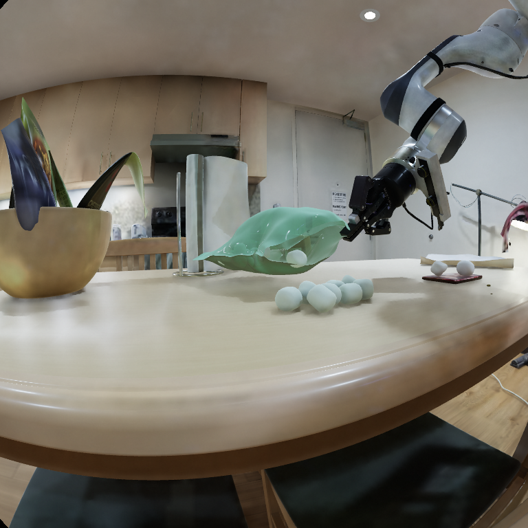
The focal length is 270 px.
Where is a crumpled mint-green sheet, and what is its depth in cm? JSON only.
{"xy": [293, 225], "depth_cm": 35.3}
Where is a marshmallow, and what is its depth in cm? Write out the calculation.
Pixel: (323, 298)
Opposite edges: (311, 289), (331, 307)
Span in the image = √((331 − 311)² + (307 − 289)²) = 27 px
Physical span ≈ 2.6 cm
Depth = focal length × physical span ÷ span in the image = 270 × 2.6 ÷ 27 = 26.0 cm
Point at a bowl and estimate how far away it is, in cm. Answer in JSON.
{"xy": [30, 267], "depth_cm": 23.1}
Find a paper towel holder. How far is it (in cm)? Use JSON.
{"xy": [180, 273], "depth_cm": 54.3}
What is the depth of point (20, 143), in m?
0.195
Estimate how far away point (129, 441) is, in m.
0.086
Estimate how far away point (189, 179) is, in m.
0.562
